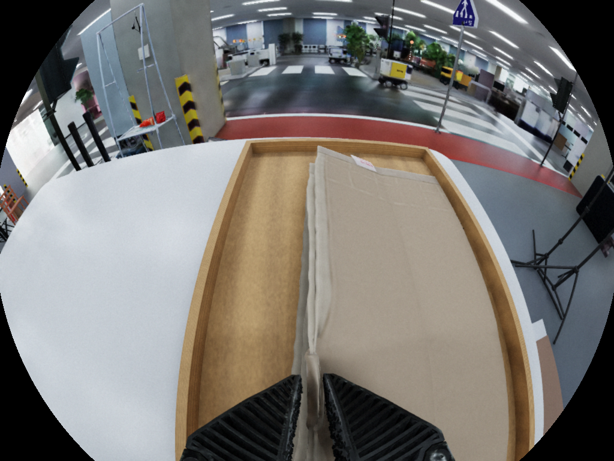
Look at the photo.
From where the camera sits, does the rack seen at [154, 128] lie nearer than the surface at [219, 393]? (yes/no) -> No
What's the range from the camera to the wooden tray seen at [224, 212]? -> 181 mm
In this picture, how far from the camera is the tripod seen at [541, 259]? -> 889 mm
the surface at [472, 196] or the surface at [482, 313] nearer to camera -> The surface at [482, 313]
